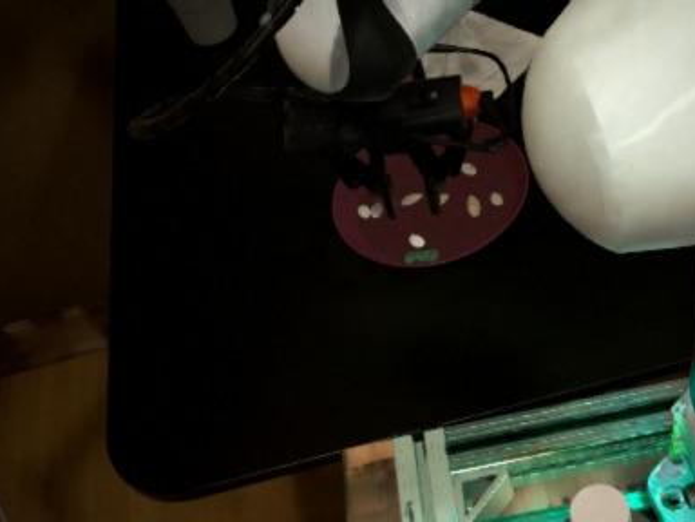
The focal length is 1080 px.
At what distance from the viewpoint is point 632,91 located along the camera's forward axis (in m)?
0.375

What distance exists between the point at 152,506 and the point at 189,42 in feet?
2.611

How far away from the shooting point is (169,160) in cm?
116.0

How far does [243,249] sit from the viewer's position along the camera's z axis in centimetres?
104.9

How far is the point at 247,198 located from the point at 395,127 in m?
0.373

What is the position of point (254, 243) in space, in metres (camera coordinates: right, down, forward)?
(-0.090, -0.017, 1.050)

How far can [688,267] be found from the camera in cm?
89.9

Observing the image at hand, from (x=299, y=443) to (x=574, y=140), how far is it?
0.553 meters

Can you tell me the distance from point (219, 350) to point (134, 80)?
431 millimetres

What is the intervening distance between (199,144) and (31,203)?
0.650m

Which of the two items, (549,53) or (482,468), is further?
(482,468)

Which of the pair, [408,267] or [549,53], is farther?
[408,267]

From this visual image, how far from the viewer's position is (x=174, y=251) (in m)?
1.072

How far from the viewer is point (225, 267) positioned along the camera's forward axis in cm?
104.0

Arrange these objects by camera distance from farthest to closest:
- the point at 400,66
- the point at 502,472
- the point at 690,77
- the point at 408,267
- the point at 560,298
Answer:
the point at 408,267, the point at 560,298, the point at 502,472, the point at 400,66, the point at 690,77

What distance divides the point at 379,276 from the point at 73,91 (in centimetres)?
76.6

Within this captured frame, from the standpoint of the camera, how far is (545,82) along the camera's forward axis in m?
0.402

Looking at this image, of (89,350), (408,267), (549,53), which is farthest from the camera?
(89,350)

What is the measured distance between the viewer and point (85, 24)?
1.485 m

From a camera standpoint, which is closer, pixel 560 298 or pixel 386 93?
pixel 386 93

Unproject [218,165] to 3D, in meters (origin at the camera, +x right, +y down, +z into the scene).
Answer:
(-0.135, -0.099, 1.135)

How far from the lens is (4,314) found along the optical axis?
1.903 metres

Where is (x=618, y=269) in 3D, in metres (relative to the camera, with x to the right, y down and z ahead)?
(0.232, 0.007, 0.917)
